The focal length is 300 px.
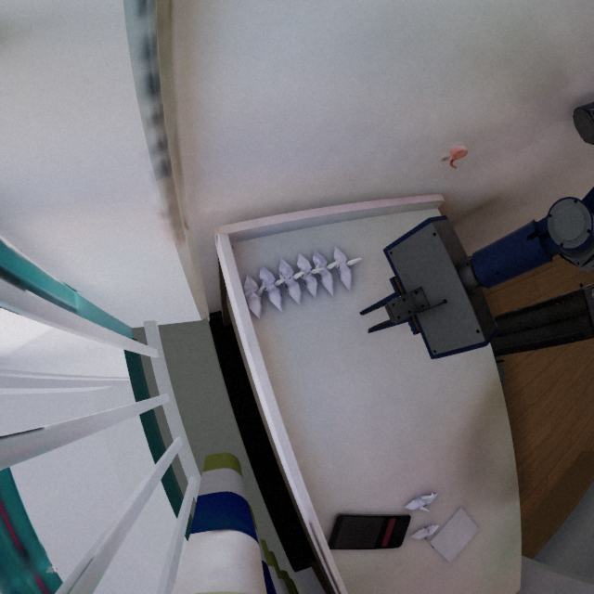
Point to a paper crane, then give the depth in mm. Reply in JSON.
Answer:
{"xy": [344, 268], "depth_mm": 509}

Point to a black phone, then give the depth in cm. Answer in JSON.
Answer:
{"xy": [355, 527], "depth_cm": 39.7}

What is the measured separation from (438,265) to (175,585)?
469 millimetres

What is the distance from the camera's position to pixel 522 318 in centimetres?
80.1

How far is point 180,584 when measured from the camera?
20.4 centimetres

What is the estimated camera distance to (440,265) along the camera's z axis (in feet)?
0.99

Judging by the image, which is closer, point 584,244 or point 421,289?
point 584,244

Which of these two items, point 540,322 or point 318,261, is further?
point 540,322

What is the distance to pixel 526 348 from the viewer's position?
0.77 metres

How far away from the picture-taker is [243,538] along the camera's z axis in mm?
334

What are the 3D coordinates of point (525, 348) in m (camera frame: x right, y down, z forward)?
(0.745, 0.168, 0.769)

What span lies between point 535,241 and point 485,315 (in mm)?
111

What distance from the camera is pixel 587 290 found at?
51.1 centimetres

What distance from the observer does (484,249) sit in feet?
0.87

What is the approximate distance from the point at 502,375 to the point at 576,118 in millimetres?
1042

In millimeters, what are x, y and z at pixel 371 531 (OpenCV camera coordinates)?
(130, 409, 400)

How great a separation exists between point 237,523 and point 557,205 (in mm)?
590

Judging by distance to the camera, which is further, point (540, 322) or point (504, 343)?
point (504, 343)

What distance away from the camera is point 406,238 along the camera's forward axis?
0.33 metres
